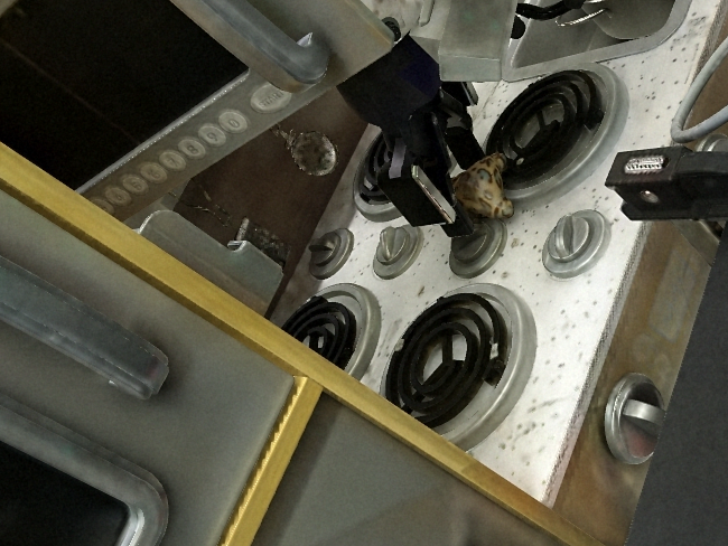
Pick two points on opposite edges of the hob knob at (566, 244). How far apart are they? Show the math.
True span ≈ 3.6 cm
Edges: (557, 262), (582, 217)
Span in pixels = √((582 − 557)² + (262 − 217)²) = 51 px
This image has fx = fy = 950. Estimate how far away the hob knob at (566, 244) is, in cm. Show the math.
Depth = focal length × true span ÷ span in pixels = 950 × 3.6 ÷ 51 = 67.1 cm
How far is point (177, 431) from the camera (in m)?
0.411
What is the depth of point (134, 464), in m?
0.394
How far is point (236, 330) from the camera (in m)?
0.429
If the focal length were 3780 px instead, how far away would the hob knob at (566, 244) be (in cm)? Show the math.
Depth = focal length × true span ÷ span in pixels = 3780 × 3.6 ÷ 51 = 266.8 cm
